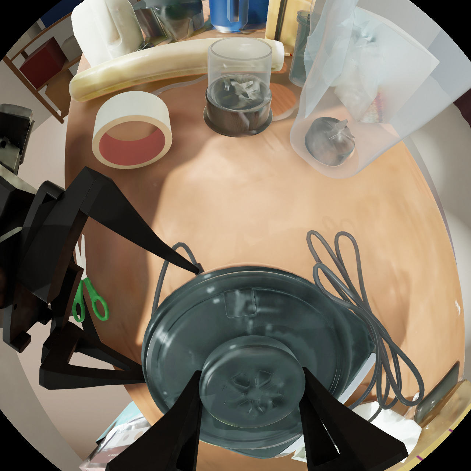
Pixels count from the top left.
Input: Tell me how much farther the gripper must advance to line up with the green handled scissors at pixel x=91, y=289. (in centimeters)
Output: Still 10.3cm.
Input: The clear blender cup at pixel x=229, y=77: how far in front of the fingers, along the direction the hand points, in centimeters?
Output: 14.4cm along the approach axis.
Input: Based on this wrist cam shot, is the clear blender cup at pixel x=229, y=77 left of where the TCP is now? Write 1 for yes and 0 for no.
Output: 1
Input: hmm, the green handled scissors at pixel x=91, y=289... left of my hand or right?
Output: Hmm, left.
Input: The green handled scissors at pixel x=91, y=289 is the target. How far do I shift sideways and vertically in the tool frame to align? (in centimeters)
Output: Go 19.0cm left and 2.2cm down.
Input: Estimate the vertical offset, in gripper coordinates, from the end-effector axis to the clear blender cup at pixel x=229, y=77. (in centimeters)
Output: You'd move 20.8cm up.
